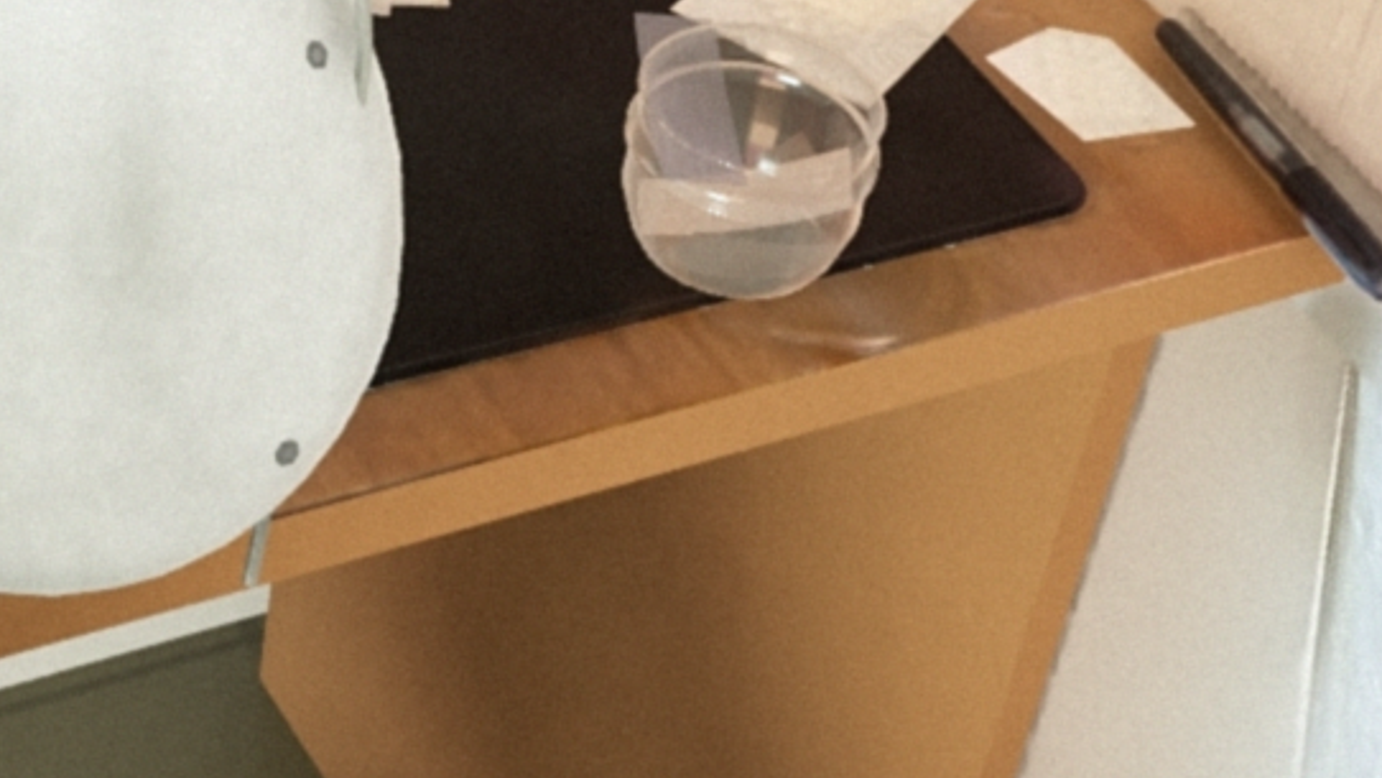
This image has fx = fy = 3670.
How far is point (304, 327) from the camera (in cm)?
60.7
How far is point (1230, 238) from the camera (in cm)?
114.2
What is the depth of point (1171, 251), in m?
1.132
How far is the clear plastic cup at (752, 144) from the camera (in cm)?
112.1
